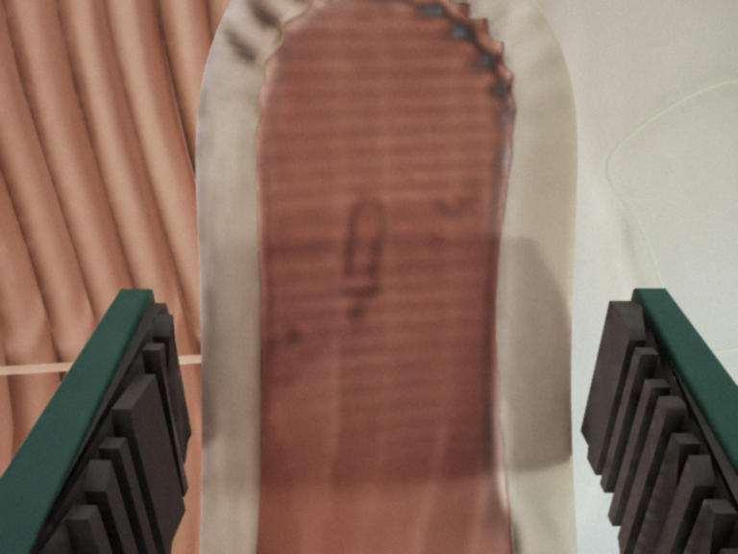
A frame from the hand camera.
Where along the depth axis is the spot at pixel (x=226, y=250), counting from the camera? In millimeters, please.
98 mm
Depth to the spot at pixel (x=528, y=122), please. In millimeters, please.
102 mm
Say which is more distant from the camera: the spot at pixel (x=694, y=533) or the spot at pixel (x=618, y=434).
the spot at pixel (x=618, y=434)
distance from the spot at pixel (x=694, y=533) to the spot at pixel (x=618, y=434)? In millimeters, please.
21 mm
